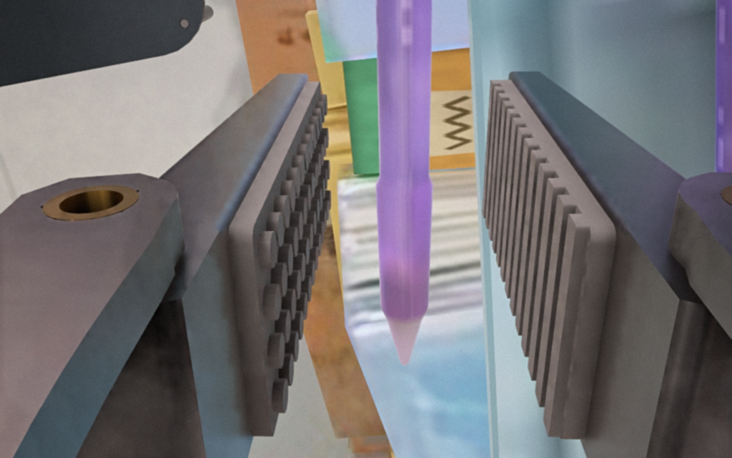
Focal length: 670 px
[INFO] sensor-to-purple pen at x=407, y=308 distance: 14 centimeters
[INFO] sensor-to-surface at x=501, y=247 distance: 9 centimeters
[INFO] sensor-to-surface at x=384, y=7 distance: 11 centimeters
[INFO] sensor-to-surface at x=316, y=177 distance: 9 centimeters
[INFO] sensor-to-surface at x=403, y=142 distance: 12 centimeters
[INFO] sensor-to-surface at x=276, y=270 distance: 6 centimeters
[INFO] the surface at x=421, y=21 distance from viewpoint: 12 centimeters
